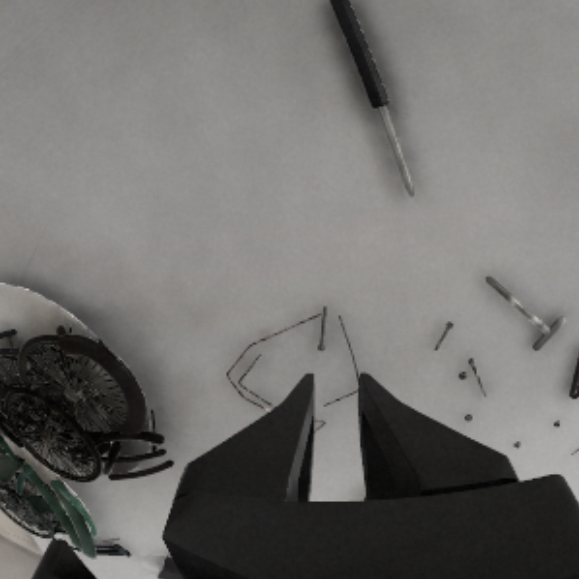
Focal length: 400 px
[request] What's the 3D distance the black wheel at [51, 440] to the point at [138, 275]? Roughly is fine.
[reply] Roughly 0.11m
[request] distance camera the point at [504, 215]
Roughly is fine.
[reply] Roughly 0.14m
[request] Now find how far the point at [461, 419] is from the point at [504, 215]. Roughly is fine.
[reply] Roughly 0.11m
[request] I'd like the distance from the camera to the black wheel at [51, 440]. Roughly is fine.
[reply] Roughly 0.18m
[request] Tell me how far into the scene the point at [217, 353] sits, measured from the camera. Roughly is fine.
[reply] Roughly 0.18m
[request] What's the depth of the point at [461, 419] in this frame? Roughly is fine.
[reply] Roughly 0.19m
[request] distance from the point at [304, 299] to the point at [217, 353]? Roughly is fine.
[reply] Roughly 0.05m
